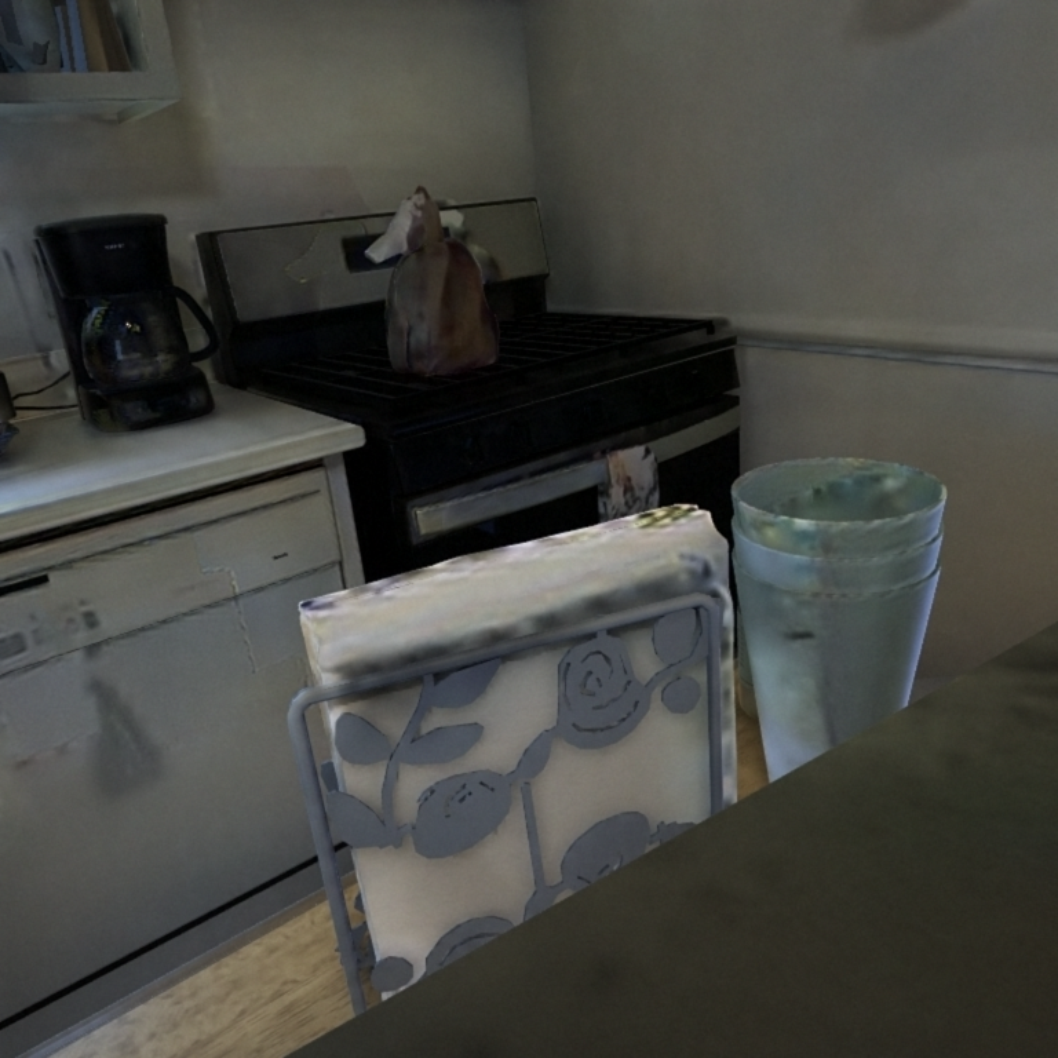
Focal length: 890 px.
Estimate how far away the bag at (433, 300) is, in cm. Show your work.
Real size ≈ 27.8 cm
Endpoints: (409, 197), (451, 374)
Apparent size = √((451 - 409)² + (374 - 197)²) = 182 px
Distance from the camera = focal length × real size / apparent size = 890 × 27.8 / 182 = 135.9 cm
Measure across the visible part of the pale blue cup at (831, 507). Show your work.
Real size ≈ 8.4 cm
Endpoints: (734, 507), (943, 507)
Apparent size = 943 - 734 = 209 px
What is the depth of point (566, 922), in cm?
11.7
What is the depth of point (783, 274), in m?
1.661
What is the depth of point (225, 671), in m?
1.278
